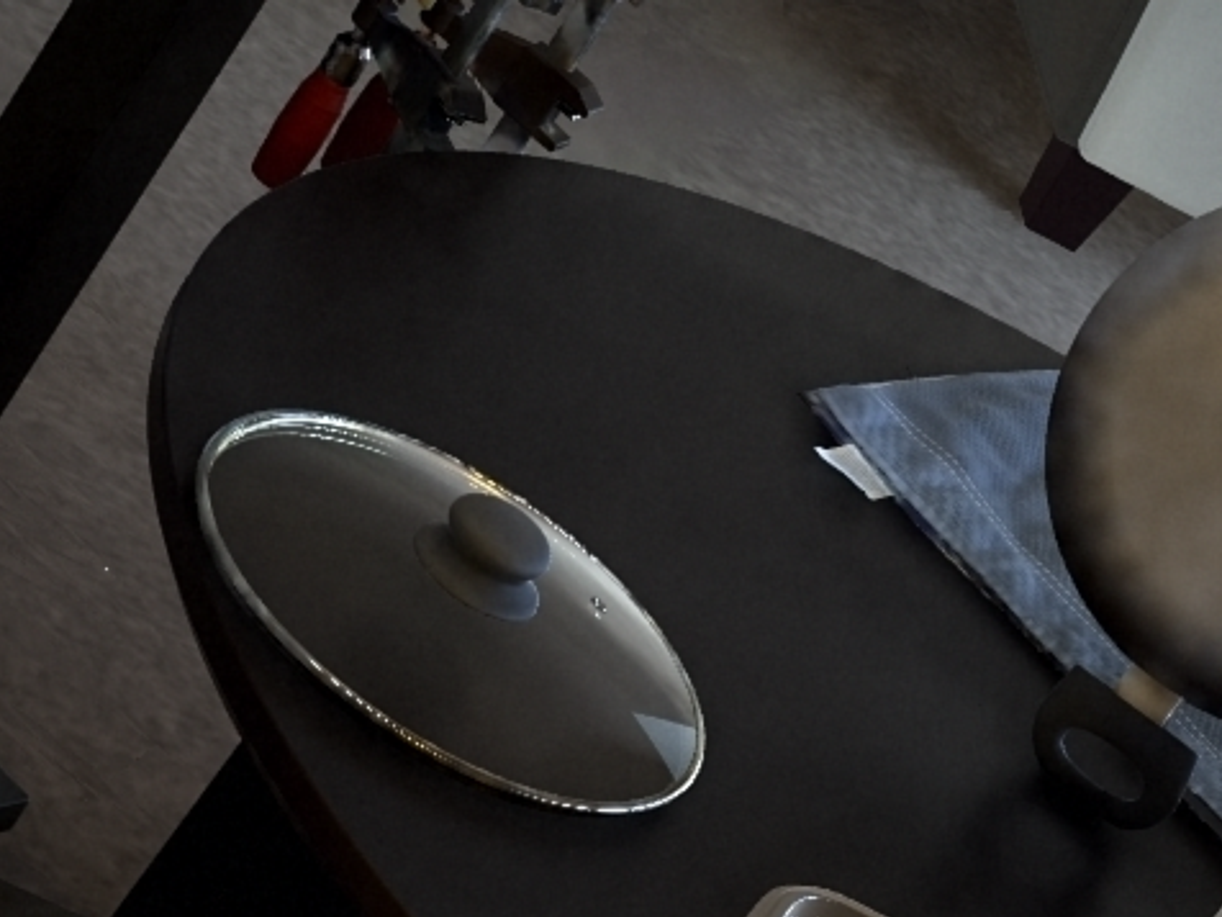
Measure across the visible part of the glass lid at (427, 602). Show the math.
Physical size: about 26.8 cm
Edge pixels: (203, 452), (693, 779)
Apparent size = sqrt((693 - 203)^2 + (779 - 452)^2) = 589 px
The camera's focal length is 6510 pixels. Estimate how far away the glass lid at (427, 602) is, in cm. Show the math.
Depth = focal length * physical size / apparent size = 6510 * 26.8 / 589 = 296.2 cm
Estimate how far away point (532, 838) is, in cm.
287.6
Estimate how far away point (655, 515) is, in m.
3.194
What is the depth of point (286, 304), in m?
3.150
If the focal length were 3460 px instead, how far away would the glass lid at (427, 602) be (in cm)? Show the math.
Depth = focal length * physical size / apparent size = 3460 * 26.8 / 589 = 157.4 cm
